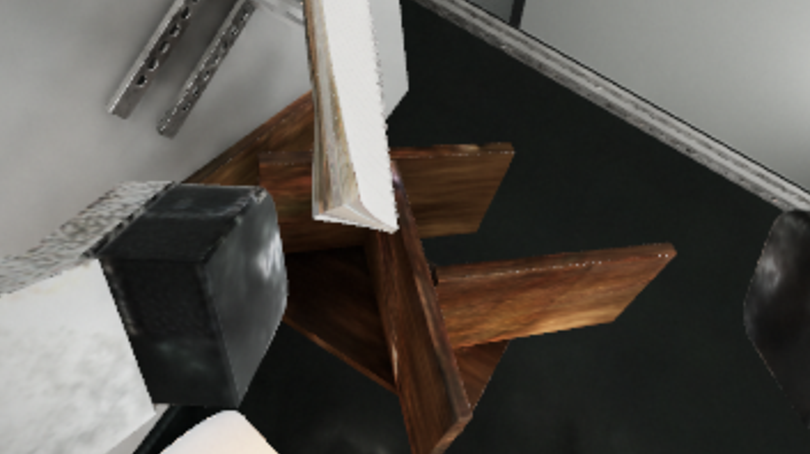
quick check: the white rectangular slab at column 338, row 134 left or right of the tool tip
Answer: left
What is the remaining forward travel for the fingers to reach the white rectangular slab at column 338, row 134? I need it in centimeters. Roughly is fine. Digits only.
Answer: 21
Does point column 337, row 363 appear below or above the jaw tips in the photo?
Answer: below
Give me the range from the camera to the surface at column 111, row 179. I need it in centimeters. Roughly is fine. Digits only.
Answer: 37
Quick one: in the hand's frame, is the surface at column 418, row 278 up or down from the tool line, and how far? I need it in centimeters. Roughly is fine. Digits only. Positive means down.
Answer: 22
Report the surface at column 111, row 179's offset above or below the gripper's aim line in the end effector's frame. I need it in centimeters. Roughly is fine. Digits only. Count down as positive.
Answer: 12
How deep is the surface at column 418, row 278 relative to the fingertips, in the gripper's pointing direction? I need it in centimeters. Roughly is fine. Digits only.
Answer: 30
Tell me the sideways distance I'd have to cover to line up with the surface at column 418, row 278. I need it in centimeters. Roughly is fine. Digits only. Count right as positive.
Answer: -5
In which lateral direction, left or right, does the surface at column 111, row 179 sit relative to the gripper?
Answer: left
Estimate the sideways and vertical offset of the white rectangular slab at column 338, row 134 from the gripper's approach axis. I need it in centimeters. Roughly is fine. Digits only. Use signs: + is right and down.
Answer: [-8, 6]
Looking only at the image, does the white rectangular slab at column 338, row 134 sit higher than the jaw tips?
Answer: yes
